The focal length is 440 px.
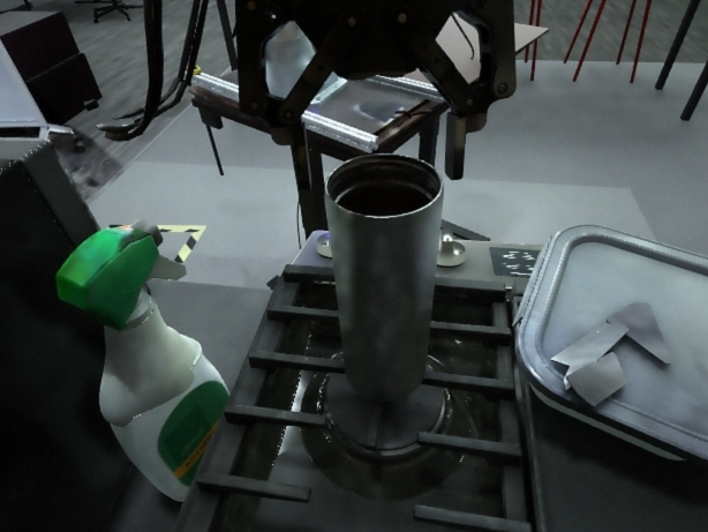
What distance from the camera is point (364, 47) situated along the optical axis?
232 millimetres

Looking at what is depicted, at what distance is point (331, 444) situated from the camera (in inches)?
16.18

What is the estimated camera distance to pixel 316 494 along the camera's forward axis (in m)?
0.397

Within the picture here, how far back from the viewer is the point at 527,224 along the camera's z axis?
2059 mm

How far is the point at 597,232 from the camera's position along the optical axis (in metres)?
0.425

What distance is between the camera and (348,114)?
3.165 feet

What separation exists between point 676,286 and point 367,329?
11.21 inches

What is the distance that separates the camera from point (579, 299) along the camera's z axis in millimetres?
381

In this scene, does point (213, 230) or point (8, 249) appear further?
point (213, 230)

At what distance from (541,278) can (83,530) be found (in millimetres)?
439

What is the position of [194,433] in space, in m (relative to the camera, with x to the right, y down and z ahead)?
(-0.139, 0.146, 0.388)

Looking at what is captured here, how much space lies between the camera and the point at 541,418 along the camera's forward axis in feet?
1.229

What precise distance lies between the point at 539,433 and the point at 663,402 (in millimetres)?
94

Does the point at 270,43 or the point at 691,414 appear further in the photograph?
the point at 270,43

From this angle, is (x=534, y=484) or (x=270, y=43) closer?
(x=534, y=484)

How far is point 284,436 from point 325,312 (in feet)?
0.422

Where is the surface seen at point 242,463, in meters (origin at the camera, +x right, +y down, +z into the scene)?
(-0.098, 0.173, 0.389)
